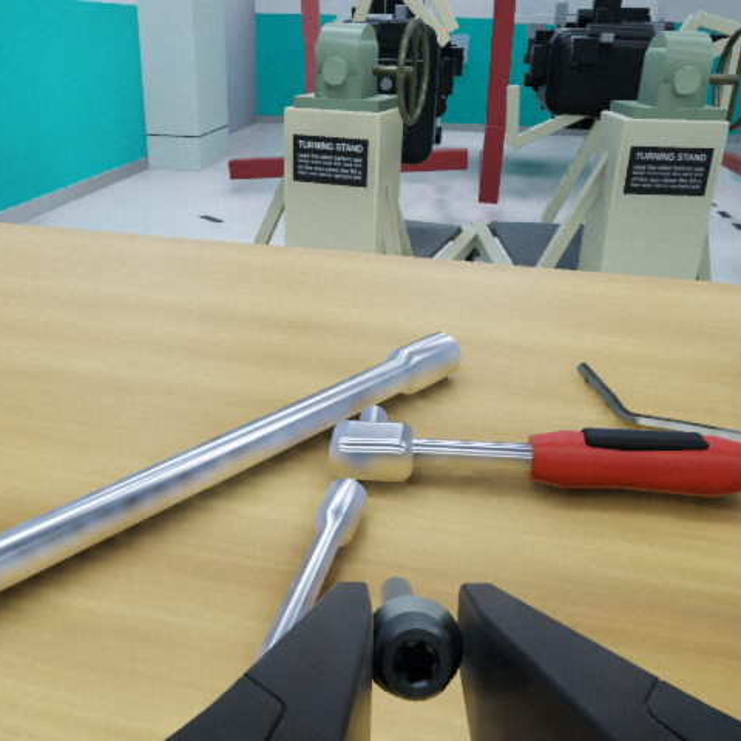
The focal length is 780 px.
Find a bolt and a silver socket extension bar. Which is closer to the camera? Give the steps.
Bolt: pixel (428, 633), depth ≈ 9.5 cm
Silver socket extension bar: pixel (338, 522), depth ≈ 24.1 cm
Depths: 9.5 < 24.1
Closer: bolt
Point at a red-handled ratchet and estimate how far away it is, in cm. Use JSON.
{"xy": [585, 468], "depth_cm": 27.1}
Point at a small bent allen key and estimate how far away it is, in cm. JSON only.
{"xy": [656, 423], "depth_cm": 32.4}
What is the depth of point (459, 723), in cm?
18.7
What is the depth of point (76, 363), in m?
0.377
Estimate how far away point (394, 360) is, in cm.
34.2
